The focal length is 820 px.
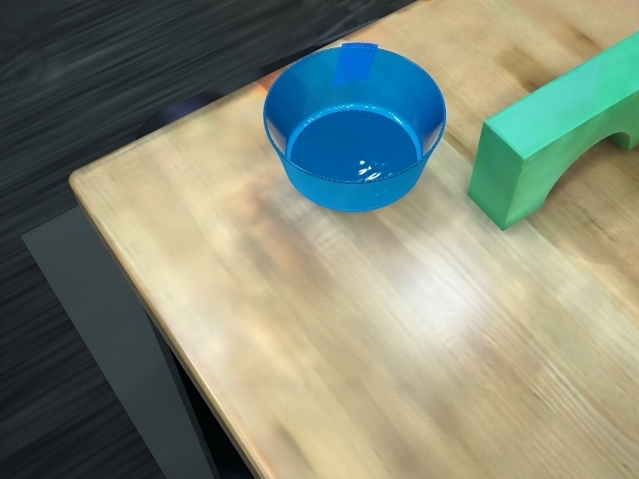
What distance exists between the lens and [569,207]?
54.9 cm

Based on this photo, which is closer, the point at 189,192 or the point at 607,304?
the point at 607,304

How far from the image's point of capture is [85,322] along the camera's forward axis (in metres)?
1.620

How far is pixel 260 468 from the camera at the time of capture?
0.456m

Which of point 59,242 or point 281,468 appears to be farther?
point 59,242

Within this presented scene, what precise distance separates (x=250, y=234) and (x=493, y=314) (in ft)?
0.542

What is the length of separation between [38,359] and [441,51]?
3.924 ft

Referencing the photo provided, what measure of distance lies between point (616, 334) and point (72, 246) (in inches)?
55.43

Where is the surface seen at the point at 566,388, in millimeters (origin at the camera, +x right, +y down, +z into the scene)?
(144, 87, 478)

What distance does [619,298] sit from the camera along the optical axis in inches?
20.09

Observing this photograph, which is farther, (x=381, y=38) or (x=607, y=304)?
(x=381, y=38)

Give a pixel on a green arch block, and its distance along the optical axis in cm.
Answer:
(567, 119), 49.3 cm

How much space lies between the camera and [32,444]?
148.2cm

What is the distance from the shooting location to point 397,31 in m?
0.647

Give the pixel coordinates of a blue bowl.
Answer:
(355, 156)

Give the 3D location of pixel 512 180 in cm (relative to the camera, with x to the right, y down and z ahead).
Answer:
(11.8, -3.6, 49.8)

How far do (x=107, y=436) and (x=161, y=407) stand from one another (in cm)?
10.8

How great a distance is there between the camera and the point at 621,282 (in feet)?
1.695

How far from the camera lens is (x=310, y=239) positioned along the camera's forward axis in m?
0.539
